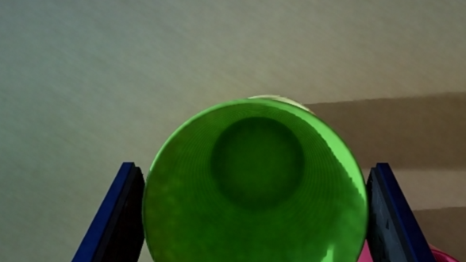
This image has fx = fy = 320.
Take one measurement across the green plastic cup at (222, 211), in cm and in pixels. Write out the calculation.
Real size ≈ 7.8 cm
Endpoints: (142, 211), (368, 211)
Apparent size = 368 - 142 = 226 px
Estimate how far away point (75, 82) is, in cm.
27.9
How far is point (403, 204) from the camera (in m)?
0.097
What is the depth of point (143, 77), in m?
0.279
